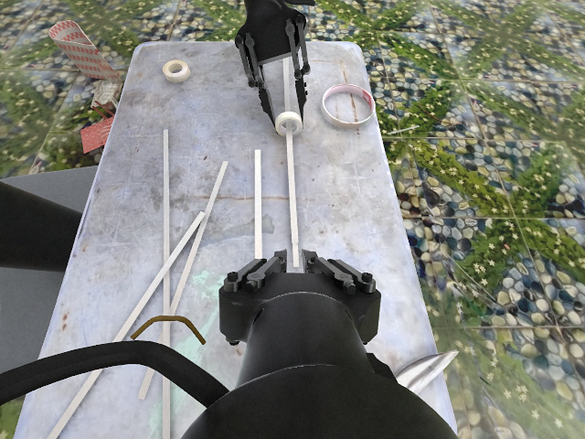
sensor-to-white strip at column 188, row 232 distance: 258 millimeters
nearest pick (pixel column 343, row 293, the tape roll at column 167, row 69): Pixel column 343, row 293
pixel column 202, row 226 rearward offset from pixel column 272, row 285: 146 millimeters
